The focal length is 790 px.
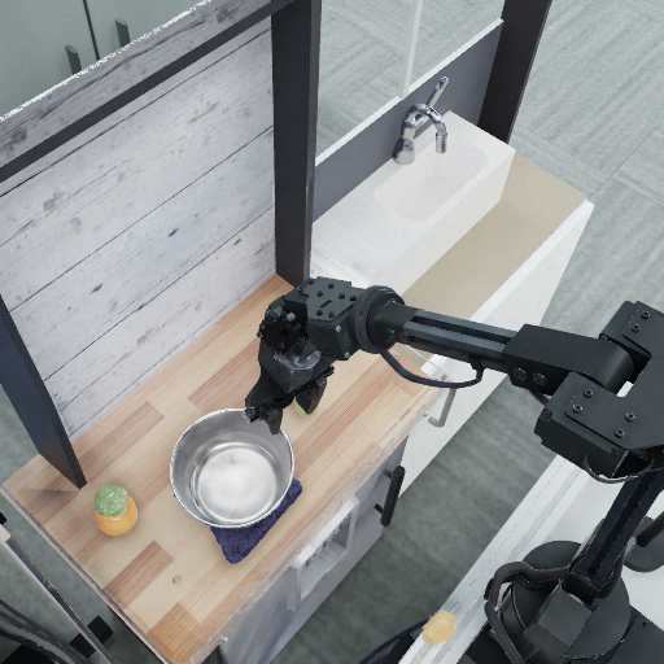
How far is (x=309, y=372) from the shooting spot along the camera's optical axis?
27.58 inches

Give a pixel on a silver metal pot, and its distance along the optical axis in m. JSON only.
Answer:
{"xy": [241, 490], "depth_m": 0.780}

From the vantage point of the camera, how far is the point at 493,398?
147.5 centimetres

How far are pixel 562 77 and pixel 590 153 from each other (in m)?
0.28

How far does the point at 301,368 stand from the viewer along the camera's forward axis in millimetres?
666

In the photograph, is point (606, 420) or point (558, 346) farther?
point (558, 346)

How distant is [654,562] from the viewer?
81.3 cm

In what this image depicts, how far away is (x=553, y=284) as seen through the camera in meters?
1.28

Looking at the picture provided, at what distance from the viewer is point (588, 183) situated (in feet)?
5.91

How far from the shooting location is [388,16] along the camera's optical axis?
83.32 inches

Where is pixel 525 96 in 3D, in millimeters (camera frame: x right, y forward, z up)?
(479, 1959, 581)

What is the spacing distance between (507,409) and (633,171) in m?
0.73

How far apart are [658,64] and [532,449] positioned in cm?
120.7

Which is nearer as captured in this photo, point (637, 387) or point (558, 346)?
point (637, 387)

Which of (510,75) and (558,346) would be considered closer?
(558,346)

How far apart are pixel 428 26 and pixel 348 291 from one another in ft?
5.63

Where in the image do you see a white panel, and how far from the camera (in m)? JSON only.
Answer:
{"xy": [525, 285], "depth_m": 1.112}

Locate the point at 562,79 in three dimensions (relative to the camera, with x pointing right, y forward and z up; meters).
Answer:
(0.581, 2.002, 0.637)

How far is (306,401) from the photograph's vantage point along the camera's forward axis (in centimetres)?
75.2
